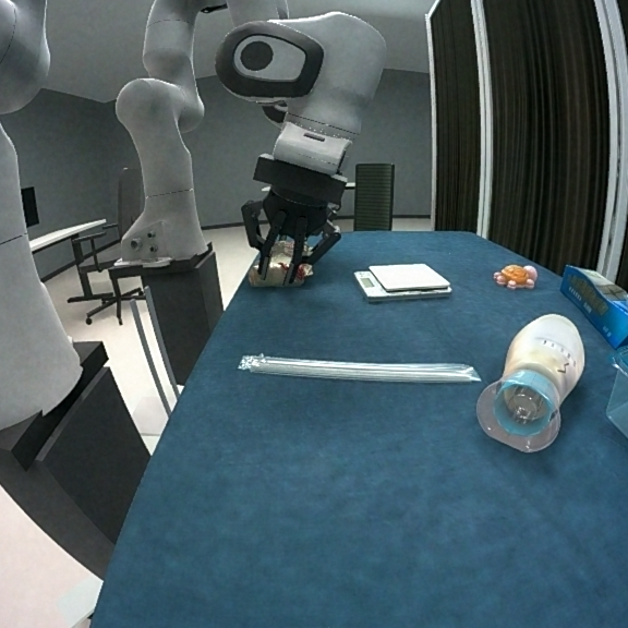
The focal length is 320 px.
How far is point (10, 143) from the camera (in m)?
0.143
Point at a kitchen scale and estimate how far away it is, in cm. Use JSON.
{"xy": [434, 287], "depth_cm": 41.8}
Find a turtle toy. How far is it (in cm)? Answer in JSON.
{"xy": [518, 277], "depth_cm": 44.8}
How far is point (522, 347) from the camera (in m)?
0.222
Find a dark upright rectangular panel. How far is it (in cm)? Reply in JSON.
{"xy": [366, 189], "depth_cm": 141.4}
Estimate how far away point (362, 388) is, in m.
0.256
